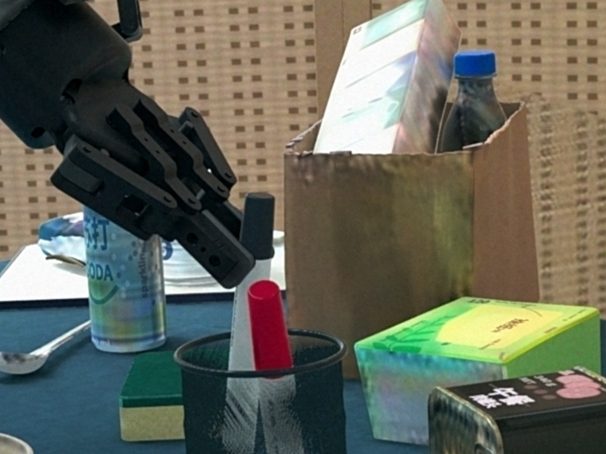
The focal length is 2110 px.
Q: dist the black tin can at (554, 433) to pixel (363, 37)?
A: 0.54 m
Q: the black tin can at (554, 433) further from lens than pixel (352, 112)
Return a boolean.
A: false
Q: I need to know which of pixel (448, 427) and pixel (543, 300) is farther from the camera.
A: pixel (543, 300)
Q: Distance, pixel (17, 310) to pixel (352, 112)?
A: 0.34 m
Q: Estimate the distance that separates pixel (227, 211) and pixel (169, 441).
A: 0.23 m
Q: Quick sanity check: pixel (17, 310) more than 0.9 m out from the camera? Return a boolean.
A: true
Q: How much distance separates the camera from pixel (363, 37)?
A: 1.56 m
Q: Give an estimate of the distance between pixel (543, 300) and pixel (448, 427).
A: 1.16 m
